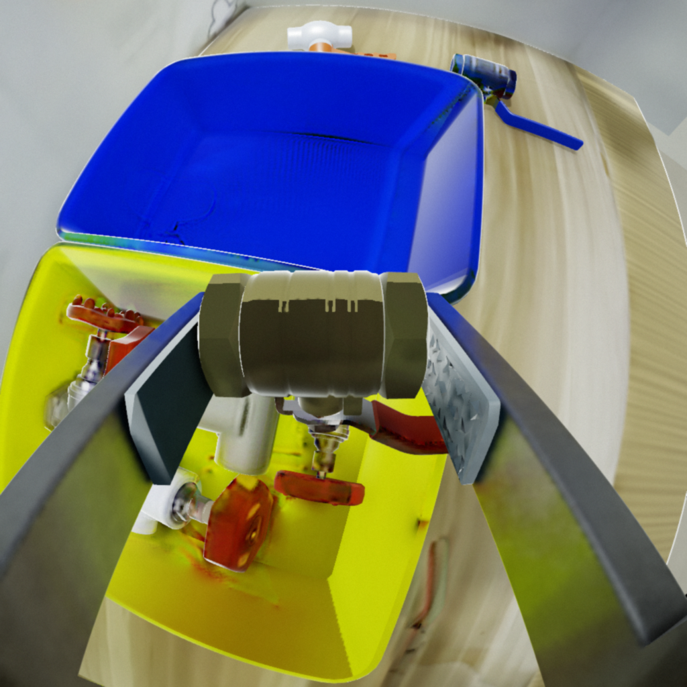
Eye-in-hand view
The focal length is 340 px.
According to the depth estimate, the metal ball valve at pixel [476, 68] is 23.5 cm from the camera.
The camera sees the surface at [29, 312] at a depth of 14.5 cm.
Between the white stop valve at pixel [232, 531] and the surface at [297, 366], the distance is 11.7 cm.
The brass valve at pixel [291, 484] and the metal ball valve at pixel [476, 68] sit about 38.3 cm from each other.
